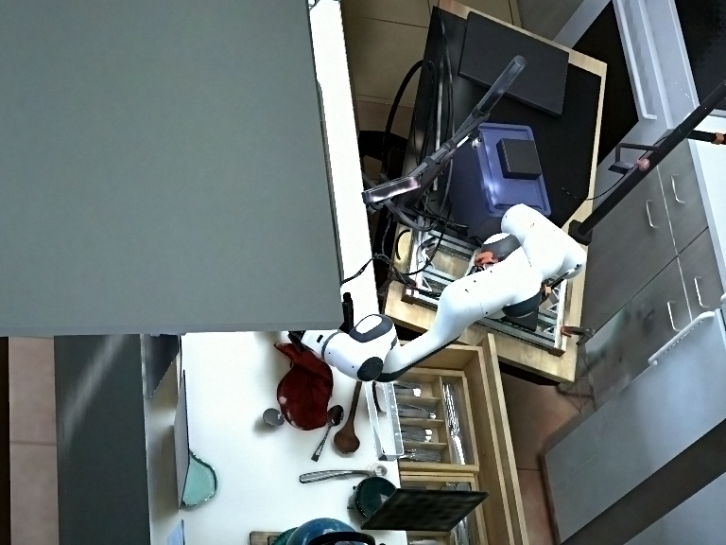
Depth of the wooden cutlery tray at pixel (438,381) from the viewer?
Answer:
468 centimetres
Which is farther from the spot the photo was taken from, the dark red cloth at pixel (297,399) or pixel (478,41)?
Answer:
pixel (478,41)
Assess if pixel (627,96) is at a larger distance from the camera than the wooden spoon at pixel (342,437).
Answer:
yes
